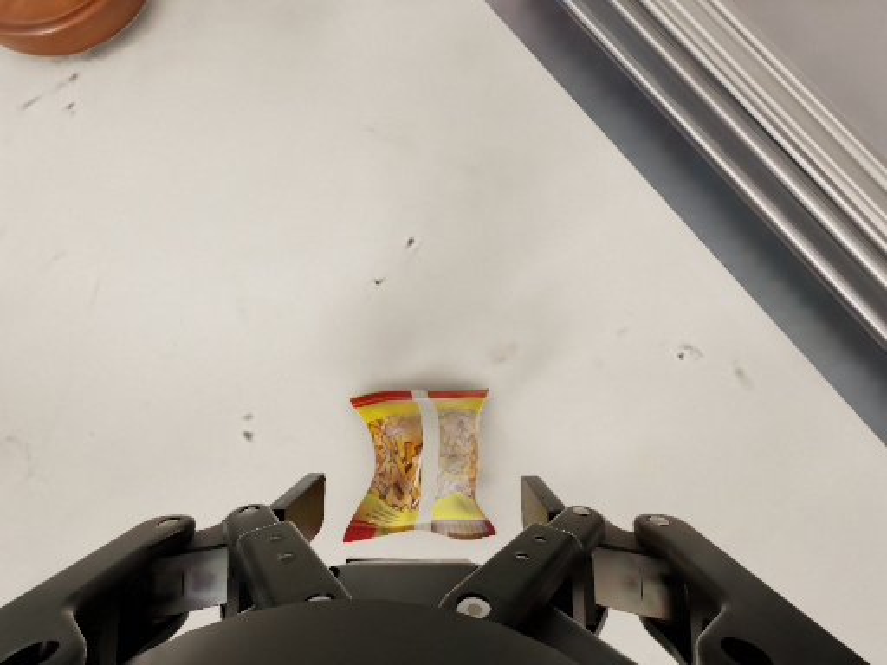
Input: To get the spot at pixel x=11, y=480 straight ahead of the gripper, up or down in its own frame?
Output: Down
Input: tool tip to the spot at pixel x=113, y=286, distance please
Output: About 250 mm
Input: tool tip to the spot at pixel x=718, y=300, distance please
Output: About 226 mm
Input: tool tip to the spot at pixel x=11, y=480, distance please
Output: About 277 mm
